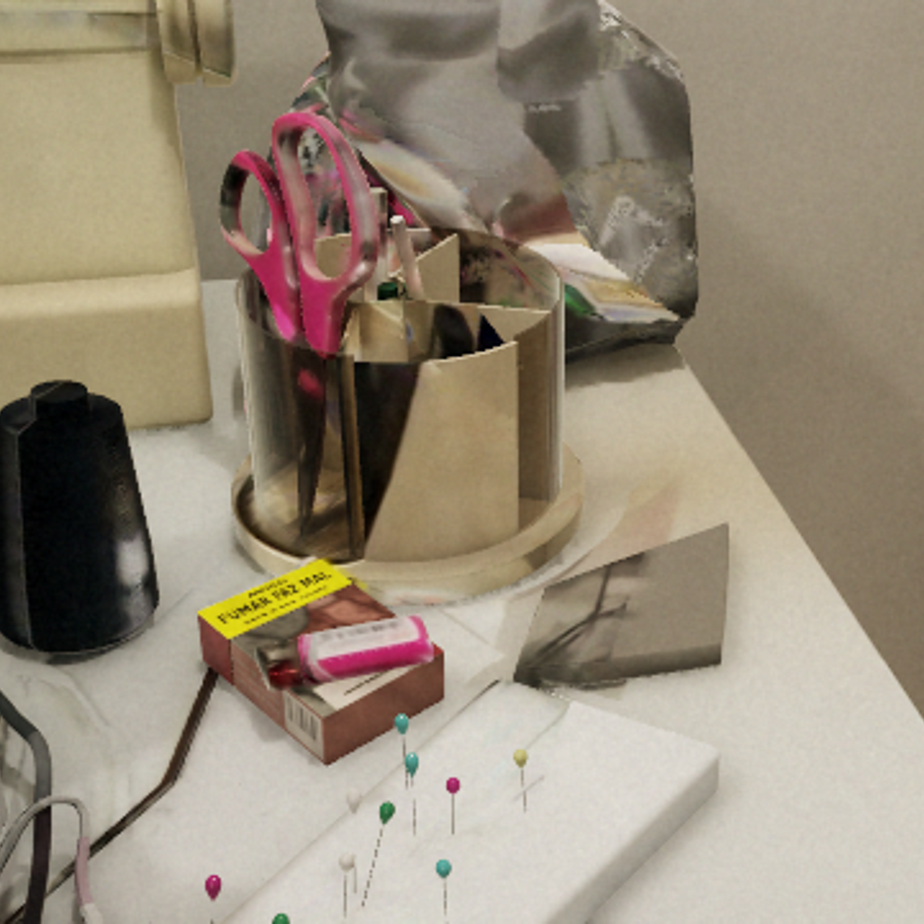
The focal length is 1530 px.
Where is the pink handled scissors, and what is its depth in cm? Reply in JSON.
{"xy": [314, 322], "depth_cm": 67.6}
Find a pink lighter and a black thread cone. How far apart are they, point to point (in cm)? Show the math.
Pink lighter: pixel (281, 660), depth ≈ 59.3 cm
Black thread cone: pixel (62, 563), depth ≈ 62.2 cm
Offset across the image ≈ 10.3 cm
Depth offset = 62.2 - 59.3 = 2.9 cm
Total distance = √(offset across the image² + depth offset²) = √(10.3² + 2.9²) = 10.7 cm
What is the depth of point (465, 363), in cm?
64.2
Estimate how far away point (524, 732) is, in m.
0.581
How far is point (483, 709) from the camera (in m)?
0.592
